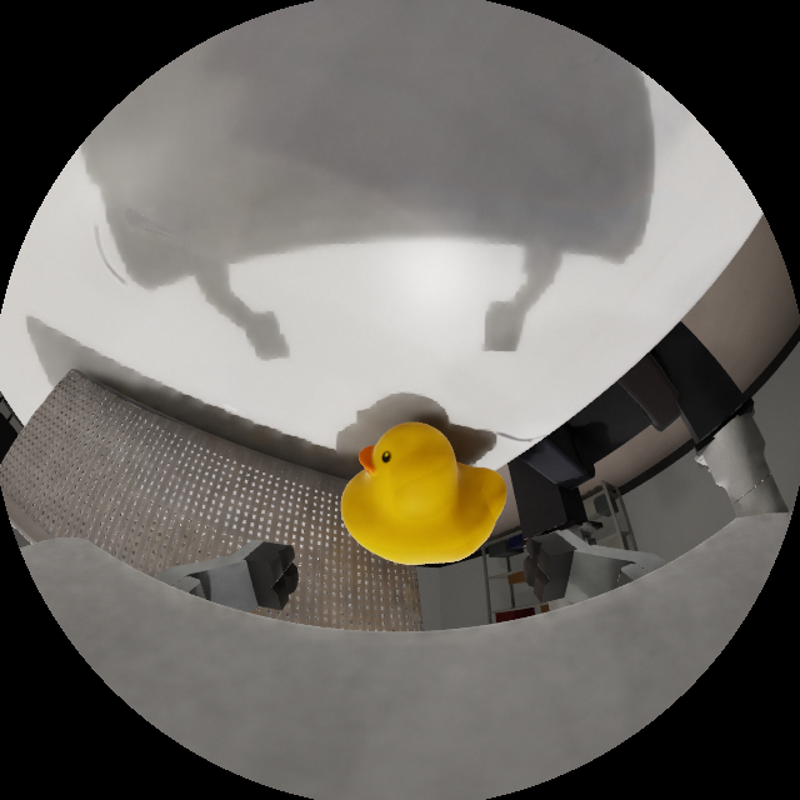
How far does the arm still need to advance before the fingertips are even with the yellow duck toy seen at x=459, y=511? 4.6 centimetres from the fingertips.
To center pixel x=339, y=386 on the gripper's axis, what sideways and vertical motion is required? You'd move 3.3 centimetres left and 6.2 centimetres up.
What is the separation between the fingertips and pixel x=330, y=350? It measures 8.7 centimetres.
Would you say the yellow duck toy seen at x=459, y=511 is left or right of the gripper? Going by the photo, right.
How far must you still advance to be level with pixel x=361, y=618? 5.3 centimetres.
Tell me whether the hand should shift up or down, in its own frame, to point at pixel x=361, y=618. Move down.
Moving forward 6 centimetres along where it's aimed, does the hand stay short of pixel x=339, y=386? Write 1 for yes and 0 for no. 0
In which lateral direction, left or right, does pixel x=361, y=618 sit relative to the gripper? That's left.
